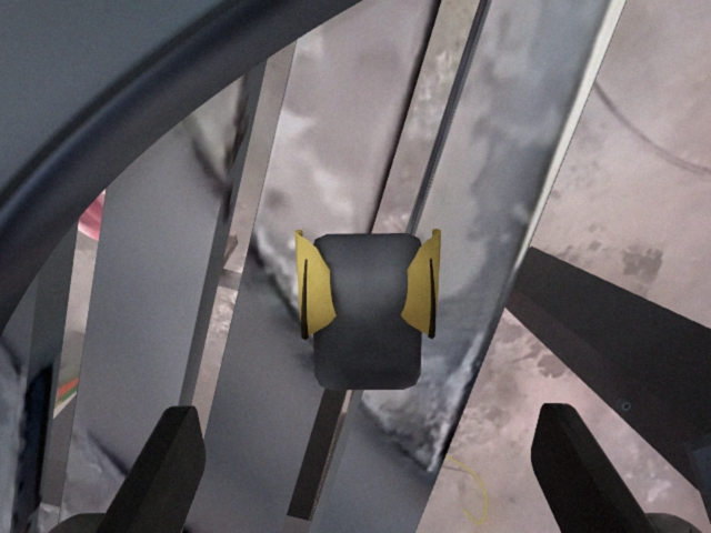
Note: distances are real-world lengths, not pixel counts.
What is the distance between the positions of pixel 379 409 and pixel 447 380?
1.48 inches

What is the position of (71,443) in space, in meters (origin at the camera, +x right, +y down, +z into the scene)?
(-0.148, 0.093, 0.216)

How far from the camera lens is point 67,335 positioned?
3.830 ft

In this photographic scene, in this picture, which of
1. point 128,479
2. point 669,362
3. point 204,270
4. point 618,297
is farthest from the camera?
point 618,297

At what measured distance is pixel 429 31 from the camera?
170 mm

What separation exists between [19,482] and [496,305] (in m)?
0.272

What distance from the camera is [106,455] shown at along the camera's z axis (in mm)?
218

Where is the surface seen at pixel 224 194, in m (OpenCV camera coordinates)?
(-0.059, -0.033, 0.188)

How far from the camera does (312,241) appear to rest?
19.0cm

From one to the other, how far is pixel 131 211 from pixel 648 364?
647 mm

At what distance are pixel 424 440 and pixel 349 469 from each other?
43 mm

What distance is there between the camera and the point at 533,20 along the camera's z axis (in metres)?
0.169

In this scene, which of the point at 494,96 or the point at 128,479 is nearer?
the point at 128,479

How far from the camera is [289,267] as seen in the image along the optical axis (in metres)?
0.193

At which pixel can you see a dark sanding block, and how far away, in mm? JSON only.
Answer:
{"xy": [351, 273], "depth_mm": 178}

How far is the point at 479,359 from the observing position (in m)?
0.205

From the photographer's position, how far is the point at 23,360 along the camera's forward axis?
20.6 centimetres

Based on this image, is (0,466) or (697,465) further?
(697,465)
